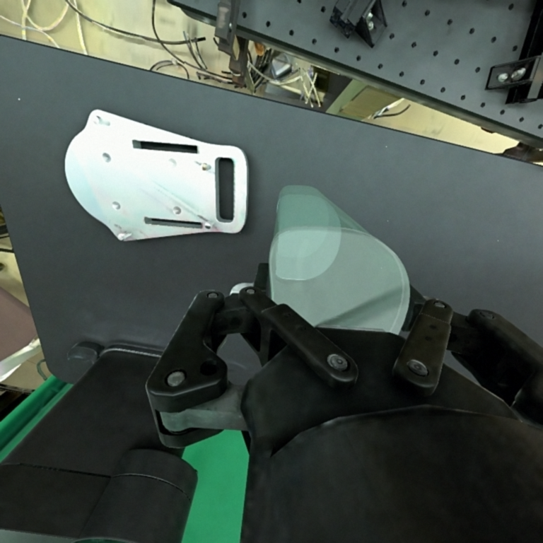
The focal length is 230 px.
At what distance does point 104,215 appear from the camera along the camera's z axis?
385 millimetres

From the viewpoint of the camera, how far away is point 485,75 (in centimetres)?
29.9

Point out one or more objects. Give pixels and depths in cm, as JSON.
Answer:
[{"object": "flat pegged plate", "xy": [140, 192], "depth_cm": 36.7}]

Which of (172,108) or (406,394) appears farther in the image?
(172,108)

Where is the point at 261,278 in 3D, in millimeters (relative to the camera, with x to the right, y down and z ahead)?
(-6, 4, 136)

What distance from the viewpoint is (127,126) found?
0.329 metres

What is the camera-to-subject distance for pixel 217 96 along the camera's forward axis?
0.328 m

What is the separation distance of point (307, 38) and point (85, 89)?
0.314 metres

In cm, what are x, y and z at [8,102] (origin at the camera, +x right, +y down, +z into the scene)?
(-38.7, -24.9, 34.3)

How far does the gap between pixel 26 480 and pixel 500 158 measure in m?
0.805

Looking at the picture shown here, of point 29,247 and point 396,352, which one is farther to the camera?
point 29,247

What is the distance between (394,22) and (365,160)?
0.494ft

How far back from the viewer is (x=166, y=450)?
1.257ft

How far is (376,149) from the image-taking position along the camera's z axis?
0.347 meters

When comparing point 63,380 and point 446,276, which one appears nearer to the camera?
point 446,276

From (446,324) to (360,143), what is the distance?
334 millimetres

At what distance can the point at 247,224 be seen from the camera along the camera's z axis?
0.404 meters

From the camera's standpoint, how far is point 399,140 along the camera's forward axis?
1.117ft
